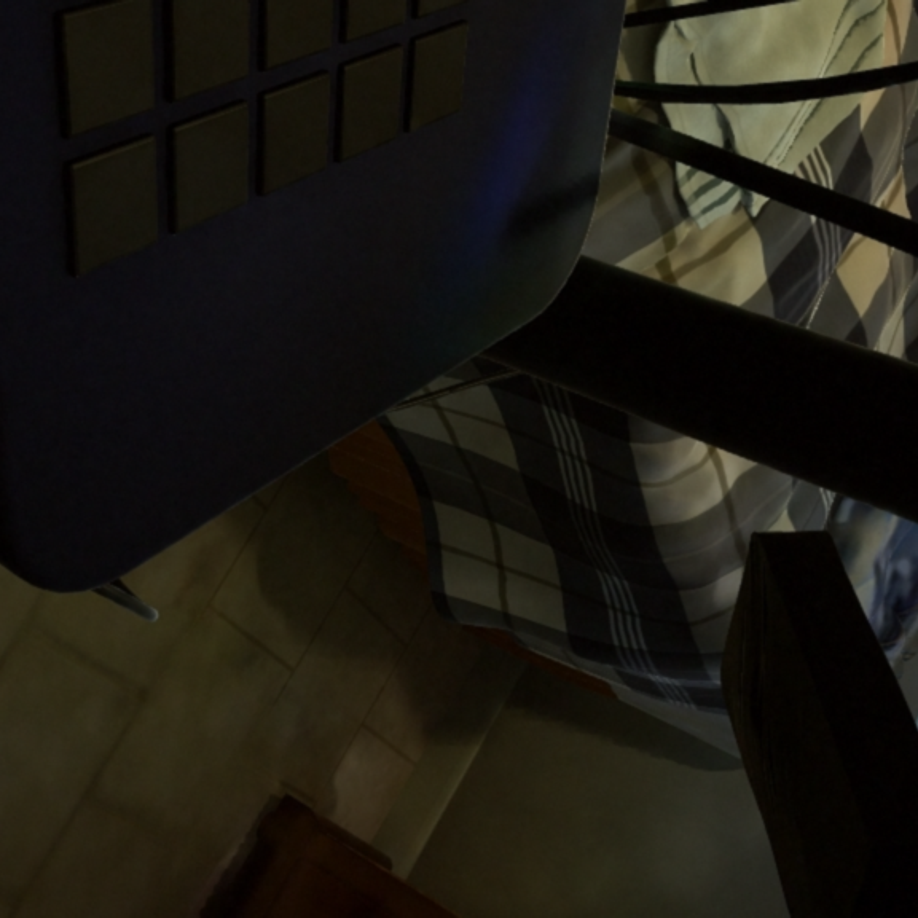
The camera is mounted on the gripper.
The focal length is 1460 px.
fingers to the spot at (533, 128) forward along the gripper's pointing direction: 5.7 in.
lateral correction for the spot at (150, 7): Left 0.7 in.
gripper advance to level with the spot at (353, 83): 3.9 in.
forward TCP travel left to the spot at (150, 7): 2.6 in.
